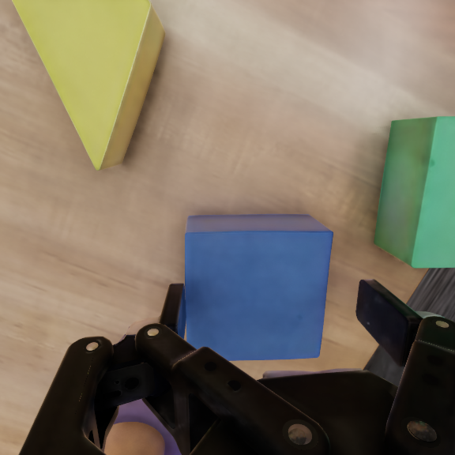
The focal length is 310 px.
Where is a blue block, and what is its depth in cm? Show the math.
Pixel: (248, 297)
Endpoints: (259, 214), (259, 360)
Size in pixels = 360 - 214 = 146 px
Physical size ≈ 8.1 cm
Depth = focal length · physical size / size in pixels = 310 · 8.1 / 146 = 17.2 cm
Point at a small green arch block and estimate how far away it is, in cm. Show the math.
Pixel: (419, 201)
Endpoints: (430, 267), (454, 116)
Size in pixels = √((454 - 430)² + (267 - 116)²) = 153 px
Physical size ≈ 7.5 cm
Depth = focal length · physical size / size in pixels = 310 · 7.5 / 153 = 15.2 cm
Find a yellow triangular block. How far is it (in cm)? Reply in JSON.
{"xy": [88, 55], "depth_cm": 12.9}
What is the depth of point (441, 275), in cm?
130.5
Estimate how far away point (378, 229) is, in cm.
19.3
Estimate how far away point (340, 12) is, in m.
0.163
